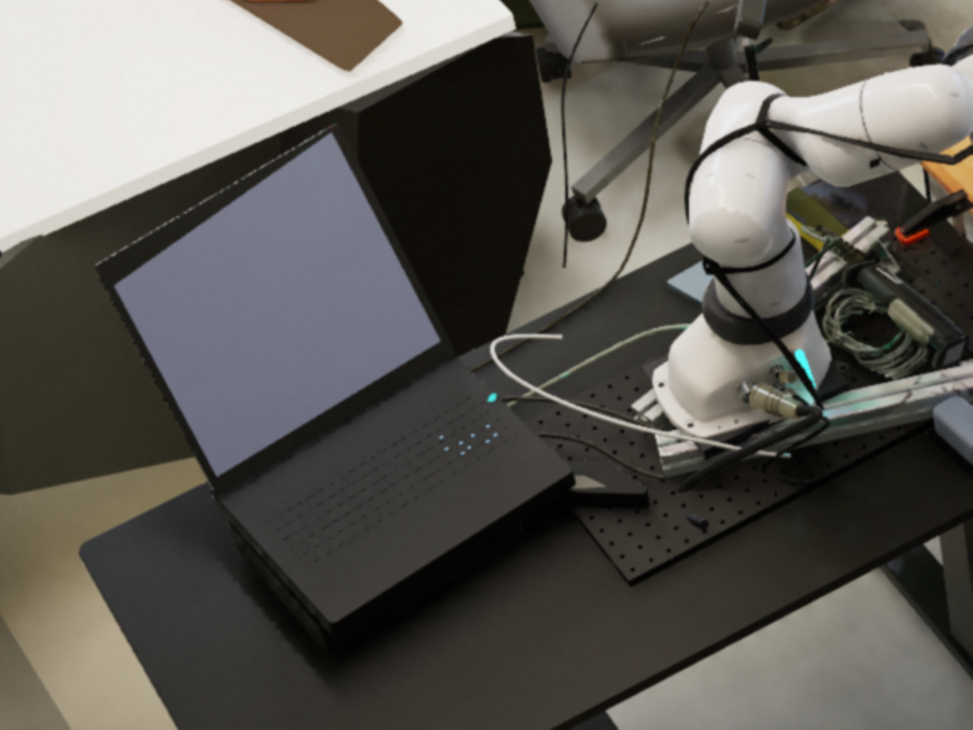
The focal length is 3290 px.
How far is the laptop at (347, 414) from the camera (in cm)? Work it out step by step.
True size ~ 54.3 cm
Edges: (209, 197), (445, 568)
Size in pixels = sqrt((445 - 209)**2 + (568 - 197)**2) = 440 px
Depth = focal length * true size / size in pixels = 3290 * 54.3 / 440 = 406.0 cm
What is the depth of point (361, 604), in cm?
391.2
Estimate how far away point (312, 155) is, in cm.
410.8
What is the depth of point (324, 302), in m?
4.12
